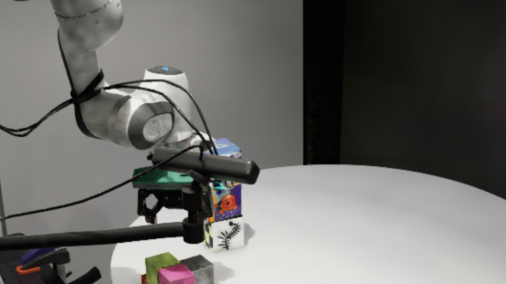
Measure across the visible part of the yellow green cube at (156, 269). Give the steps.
True span ~ 7.5 cm
Edge pixels: (147, 282), (169, 252)
Span in pixels = sqrt((169 - 147)**2 + (282 - 252)**2) = 37 px
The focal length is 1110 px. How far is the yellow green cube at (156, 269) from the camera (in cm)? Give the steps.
Distance from the camera = focal length * true span / span in pixels = 1110 * 7.5 / 37 = 225.0 cm
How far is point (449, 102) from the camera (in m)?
2.968
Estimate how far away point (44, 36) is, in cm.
292.4
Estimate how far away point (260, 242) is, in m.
2.495
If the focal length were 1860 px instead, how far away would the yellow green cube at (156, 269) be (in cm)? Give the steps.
Distance from the camera = focal length * true span / span in pixels = 1860 * 7.5 / 37 = 377.0 cm
